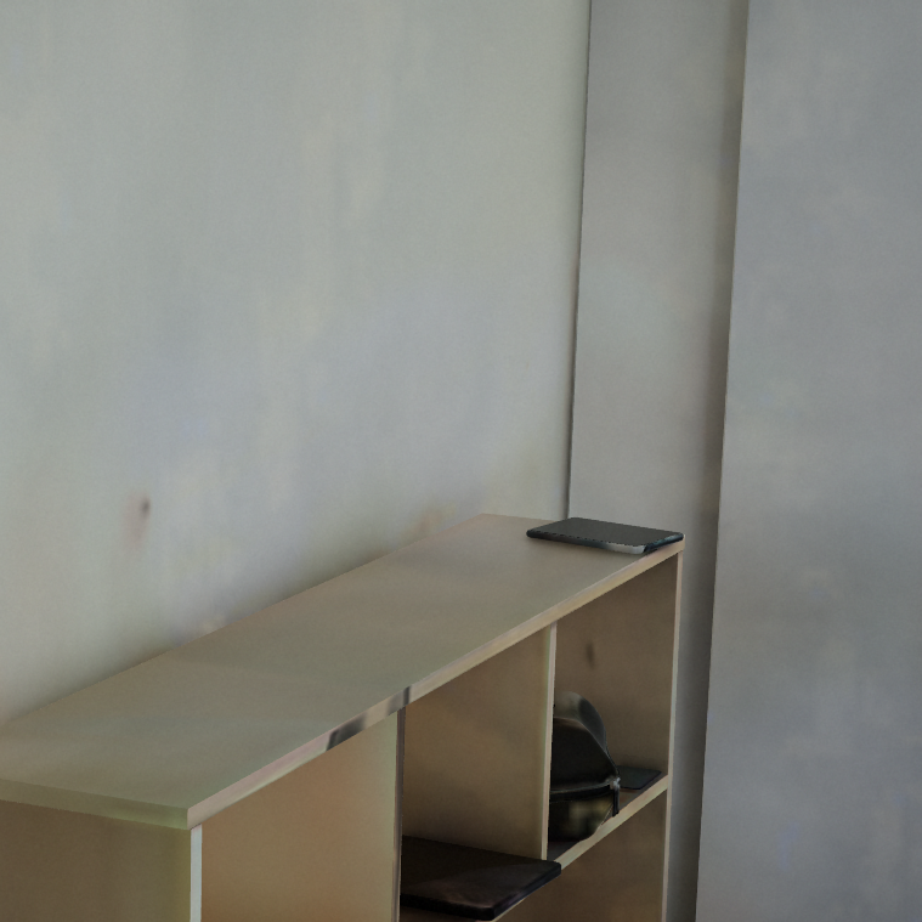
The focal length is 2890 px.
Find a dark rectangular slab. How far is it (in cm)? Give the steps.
Location: (607, 537)
Opposite edges: (541, 526), (669, 544)
Size in the image = √((669 − 541)² + (544 − 526)²) = 129 px
Real size ≈ 15.0 cm
Depth = focal length × real size ÷ size in the image = 2890 × 15.0 ÷ 129 = 336.0 cm
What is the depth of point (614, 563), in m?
3.131
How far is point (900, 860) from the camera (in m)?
3.594
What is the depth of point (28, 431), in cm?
247.1
